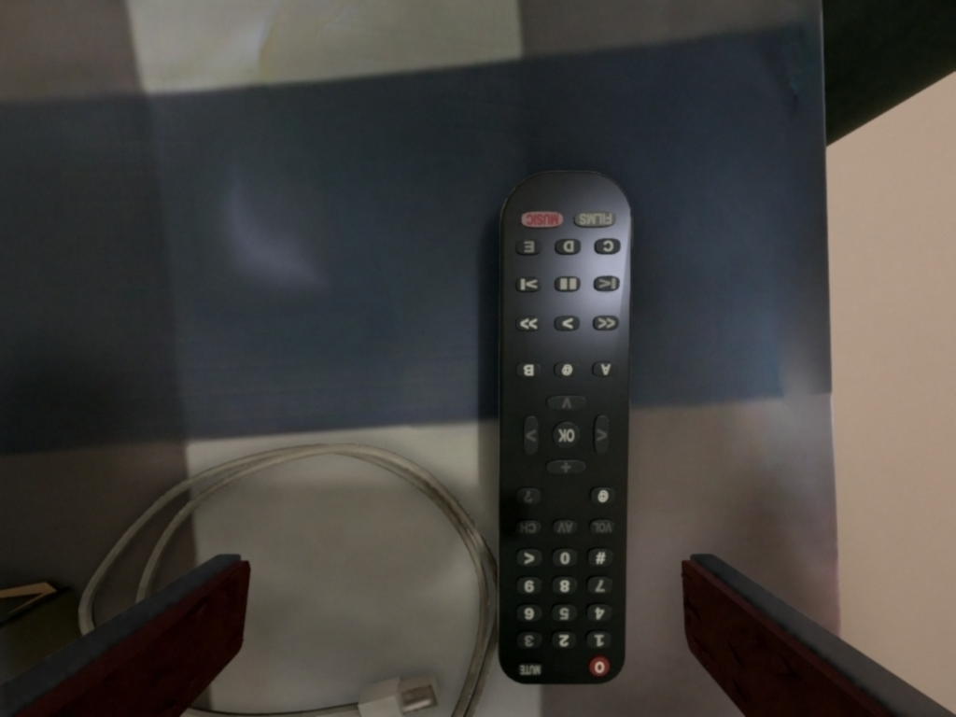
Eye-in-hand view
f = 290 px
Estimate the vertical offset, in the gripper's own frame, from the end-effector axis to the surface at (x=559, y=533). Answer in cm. down: 1.5
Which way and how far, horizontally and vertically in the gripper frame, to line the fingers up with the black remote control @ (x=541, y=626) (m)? right: 0.029, down: 0.055
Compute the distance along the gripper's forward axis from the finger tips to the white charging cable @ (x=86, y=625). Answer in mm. 88
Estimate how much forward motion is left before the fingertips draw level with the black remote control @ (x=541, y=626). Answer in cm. 6.9
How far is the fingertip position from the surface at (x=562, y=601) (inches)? 3.5
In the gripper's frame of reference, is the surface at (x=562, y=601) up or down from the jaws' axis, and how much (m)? down: 0.044
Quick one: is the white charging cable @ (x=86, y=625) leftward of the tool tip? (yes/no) yes
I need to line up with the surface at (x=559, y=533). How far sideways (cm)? right: 3.6
